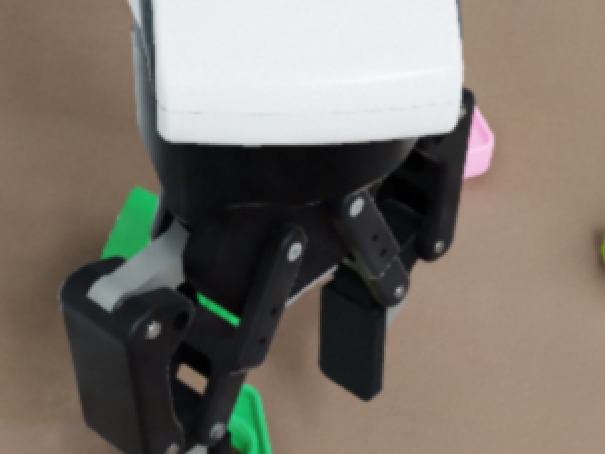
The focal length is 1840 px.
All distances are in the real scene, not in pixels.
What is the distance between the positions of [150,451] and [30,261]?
20.9 cm

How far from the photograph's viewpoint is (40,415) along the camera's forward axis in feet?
2.049

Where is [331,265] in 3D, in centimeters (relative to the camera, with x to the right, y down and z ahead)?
(0.8, 1.1, 51.9)

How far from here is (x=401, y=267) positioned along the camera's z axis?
54.6cm

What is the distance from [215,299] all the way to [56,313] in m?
0.184

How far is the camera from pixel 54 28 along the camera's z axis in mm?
781

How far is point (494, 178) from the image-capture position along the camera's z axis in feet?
2.418

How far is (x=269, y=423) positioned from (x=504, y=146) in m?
0.182

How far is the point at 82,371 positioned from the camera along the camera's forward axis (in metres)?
0.481

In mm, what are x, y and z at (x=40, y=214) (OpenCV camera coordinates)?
(-100, -5, 696)

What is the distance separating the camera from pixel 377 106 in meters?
0.377

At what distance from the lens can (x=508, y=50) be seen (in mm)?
799

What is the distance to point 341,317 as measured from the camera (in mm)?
566

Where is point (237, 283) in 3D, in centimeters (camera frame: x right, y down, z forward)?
(-1.7, 1.5, 48.6)

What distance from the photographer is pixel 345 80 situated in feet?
1.227
